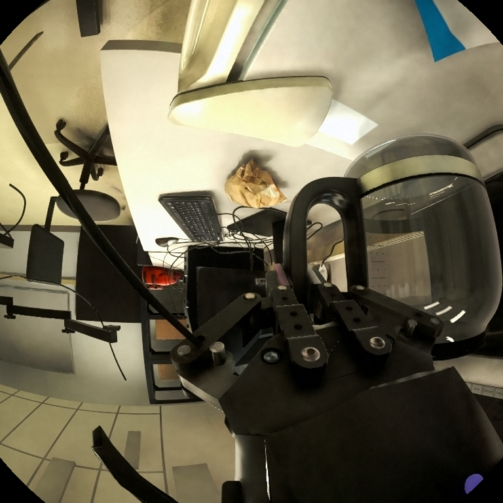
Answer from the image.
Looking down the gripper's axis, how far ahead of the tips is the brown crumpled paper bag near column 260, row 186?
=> 28.8 centimetres
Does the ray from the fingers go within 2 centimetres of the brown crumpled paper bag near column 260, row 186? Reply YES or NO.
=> NO
